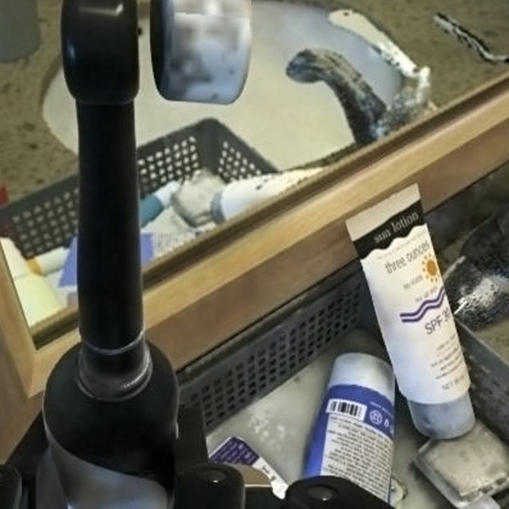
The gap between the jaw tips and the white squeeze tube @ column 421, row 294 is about 24.0 cm.
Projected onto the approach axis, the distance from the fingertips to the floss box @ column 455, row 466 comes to 18.4 cm.
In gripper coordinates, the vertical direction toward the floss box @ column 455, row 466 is down.
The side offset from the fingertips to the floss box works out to 17.2 cm right.
